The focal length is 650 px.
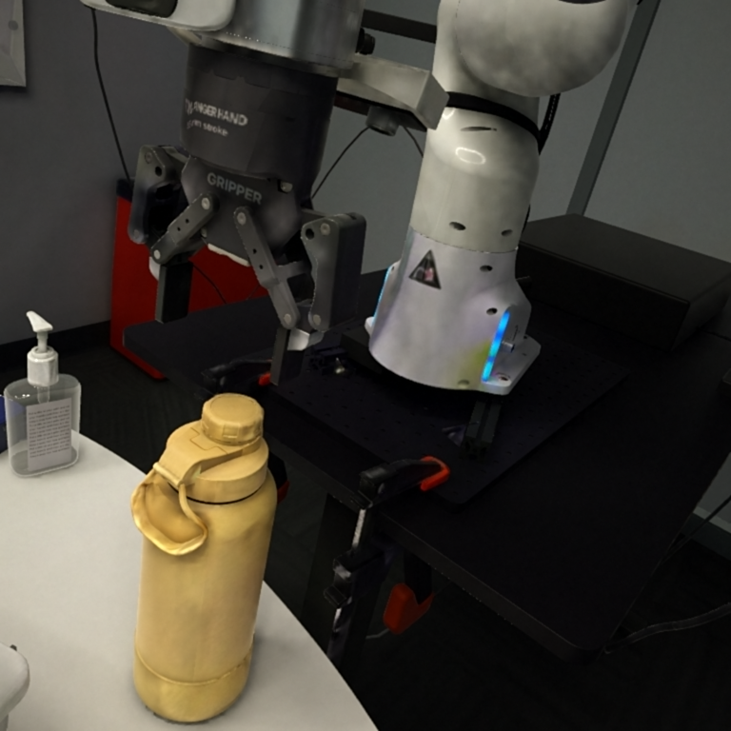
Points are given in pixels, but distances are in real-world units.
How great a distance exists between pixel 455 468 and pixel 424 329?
0.139 metres

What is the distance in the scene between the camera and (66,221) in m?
2.088

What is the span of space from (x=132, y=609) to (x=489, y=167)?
508 millimetres

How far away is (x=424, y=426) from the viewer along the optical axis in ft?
2.164

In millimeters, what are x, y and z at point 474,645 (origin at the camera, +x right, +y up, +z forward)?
(260, -668, 1547)

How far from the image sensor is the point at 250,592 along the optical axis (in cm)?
46.7

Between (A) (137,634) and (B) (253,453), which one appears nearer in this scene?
(B) (253,453)

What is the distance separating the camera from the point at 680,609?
179.6 centimetres

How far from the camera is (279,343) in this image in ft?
1.179

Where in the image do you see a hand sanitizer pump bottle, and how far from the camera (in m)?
(36, 447), 0.690 m

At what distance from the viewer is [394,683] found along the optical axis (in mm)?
1414

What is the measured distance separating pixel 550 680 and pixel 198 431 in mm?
1384

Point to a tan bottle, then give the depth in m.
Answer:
(194, 590), 0.437 m

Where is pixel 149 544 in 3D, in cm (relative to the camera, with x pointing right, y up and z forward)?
(-14.5, -12.1, 43.8)

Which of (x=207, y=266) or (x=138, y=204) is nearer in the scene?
(x=138, y=204)

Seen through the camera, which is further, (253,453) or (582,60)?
(582,60)

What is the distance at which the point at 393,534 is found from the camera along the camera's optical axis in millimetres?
544

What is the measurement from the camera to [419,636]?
5.052 feet

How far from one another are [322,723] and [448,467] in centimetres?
23.8
